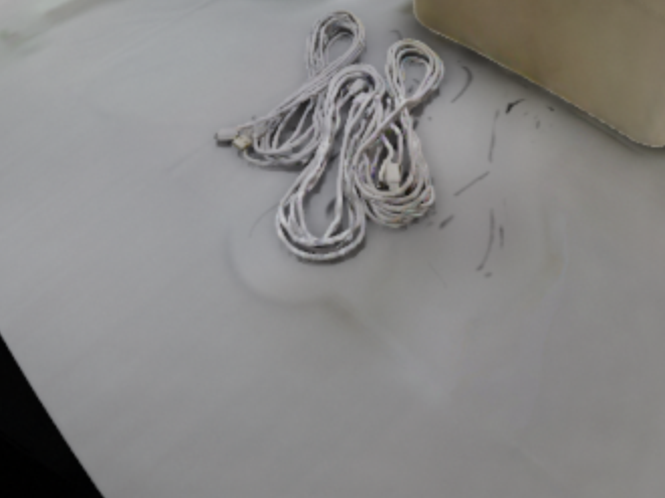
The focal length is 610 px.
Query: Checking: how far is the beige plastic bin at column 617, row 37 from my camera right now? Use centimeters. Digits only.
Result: 37
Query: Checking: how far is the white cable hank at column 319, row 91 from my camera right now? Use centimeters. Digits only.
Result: 46
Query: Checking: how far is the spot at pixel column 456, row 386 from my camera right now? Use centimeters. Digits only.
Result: 32
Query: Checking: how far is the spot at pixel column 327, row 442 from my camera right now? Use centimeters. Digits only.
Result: 31
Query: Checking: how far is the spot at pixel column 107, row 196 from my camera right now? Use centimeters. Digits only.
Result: 44
